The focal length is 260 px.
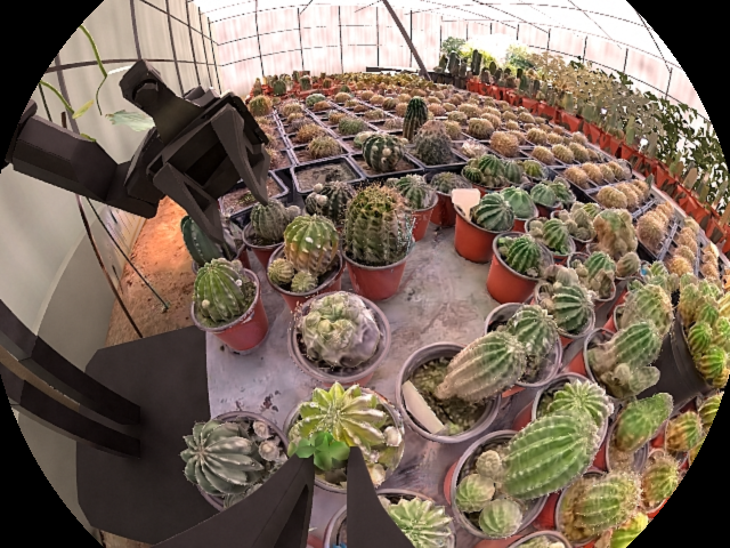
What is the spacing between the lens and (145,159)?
10.62 inches

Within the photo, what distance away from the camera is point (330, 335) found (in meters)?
0.255

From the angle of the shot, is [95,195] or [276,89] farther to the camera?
[276,89]

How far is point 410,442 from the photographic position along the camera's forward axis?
0.279 metres

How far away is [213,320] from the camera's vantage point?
305mm

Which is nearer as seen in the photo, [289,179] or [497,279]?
[497,279]

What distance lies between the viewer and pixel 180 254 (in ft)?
4.082

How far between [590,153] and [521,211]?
0.807 m

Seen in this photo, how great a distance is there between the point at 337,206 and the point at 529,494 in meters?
0.441

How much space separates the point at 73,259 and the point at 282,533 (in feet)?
5.011

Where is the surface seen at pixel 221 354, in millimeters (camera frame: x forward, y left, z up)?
(365, 232, -130)

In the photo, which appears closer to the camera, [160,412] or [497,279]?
[497,279]

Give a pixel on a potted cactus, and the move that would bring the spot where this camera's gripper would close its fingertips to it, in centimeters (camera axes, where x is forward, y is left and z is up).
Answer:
[313, 151], offset (52.5, 12.0, 37.6)

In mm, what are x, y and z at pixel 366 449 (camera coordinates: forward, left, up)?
(165, -1, -131)

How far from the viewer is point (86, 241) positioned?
79.4cm

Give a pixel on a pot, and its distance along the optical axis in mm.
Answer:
(513, 488), 142 mm

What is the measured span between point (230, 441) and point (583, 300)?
0.415 m

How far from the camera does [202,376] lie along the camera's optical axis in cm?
52.6

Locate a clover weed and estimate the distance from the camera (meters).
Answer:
(331,473), 0.075 meters

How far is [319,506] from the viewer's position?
8.73 inches
